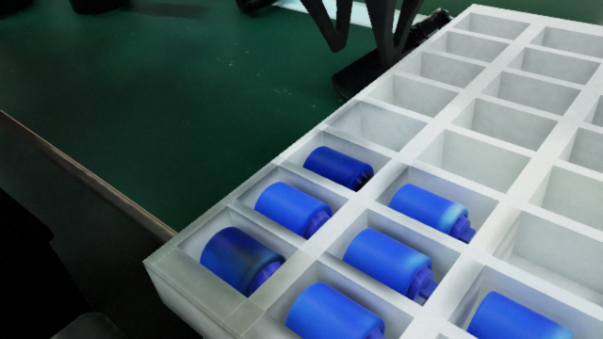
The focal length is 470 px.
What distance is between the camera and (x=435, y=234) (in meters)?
0.220

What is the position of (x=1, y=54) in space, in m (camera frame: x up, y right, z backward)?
(0.130, -0.338, -0.536)

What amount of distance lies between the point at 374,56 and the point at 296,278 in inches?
10.09

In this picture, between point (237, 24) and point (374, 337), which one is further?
point (237, 24)

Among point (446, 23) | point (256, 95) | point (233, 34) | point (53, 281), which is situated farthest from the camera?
point (53, 281)

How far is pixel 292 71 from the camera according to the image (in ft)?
1.418

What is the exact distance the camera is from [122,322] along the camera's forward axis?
1.092 meters

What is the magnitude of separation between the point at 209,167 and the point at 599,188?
23.6 centimetres

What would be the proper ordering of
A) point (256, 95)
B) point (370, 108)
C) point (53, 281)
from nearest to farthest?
1. point (370, 108)
2. point (256, 95)
3. point (53, 281)

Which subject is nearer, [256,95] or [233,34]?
[256,95]

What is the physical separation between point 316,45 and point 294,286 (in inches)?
12.22

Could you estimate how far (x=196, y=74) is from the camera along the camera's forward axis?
447 mm

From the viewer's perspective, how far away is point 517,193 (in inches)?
9.25

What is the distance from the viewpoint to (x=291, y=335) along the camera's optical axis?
0.619 ft

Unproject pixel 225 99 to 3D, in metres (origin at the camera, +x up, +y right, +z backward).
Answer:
(0.060, -0.065, -0.406)

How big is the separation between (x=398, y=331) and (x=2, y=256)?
904mm

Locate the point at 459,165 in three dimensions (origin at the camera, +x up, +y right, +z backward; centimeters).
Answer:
(0.3, 9.6, -28.9)

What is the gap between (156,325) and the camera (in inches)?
42.38

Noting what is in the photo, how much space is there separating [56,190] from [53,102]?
1.197 meters

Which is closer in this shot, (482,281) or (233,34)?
(482,281)

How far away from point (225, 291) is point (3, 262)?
2.784ft

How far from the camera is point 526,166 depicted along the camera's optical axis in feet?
0.818

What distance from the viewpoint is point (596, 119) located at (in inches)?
11.83
